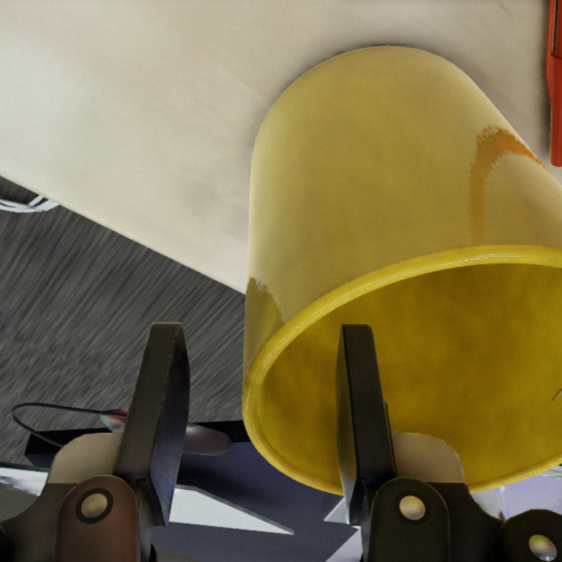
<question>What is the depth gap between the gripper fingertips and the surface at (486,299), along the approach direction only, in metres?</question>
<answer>Roughly 0.038 m.</answer>
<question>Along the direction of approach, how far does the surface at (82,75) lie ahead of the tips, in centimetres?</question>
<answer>Approximately 7.9 cm.</answer>
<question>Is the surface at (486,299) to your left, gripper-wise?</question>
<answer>no</answer>
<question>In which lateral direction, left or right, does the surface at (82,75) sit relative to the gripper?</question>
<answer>The answer is left.</answer>
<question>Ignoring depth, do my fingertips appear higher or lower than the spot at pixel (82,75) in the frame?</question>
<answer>The fingertips are lower in the frame.</answer>
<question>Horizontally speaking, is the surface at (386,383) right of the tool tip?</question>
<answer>yes</answer>
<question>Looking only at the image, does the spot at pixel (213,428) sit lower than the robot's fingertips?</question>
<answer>Yes.</answer>
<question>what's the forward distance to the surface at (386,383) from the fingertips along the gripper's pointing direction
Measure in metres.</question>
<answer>That'd be 0.019 m.</answer>
